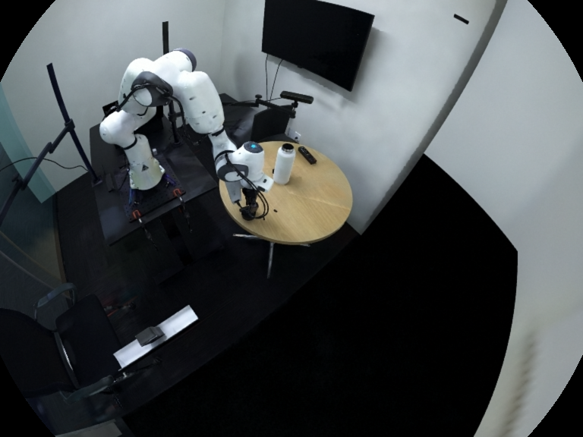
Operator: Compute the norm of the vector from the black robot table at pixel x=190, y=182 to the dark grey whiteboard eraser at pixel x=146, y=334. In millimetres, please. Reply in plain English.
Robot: roughly 761 mm
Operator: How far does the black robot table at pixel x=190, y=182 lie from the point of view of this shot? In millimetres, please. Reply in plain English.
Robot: Somewhere near 991 mm.
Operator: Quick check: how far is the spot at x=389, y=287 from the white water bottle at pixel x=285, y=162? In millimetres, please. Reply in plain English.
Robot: It's about 1386 mm.
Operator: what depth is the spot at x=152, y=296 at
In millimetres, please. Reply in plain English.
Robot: Looks like 1306 mm.
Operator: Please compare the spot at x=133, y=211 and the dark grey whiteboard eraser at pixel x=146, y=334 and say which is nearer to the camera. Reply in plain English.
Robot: Pretty sure it's the dark grey whiteboard eraser at pixel x=146, y=334.
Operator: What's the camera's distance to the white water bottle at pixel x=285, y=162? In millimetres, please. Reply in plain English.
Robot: Its depth is about 1079 mm.
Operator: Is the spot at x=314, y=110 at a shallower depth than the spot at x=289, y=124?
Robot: Yes.
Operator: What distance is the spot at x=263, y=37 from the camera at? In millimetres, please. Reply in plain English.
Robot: It's roughly 1418 mm from the lens.
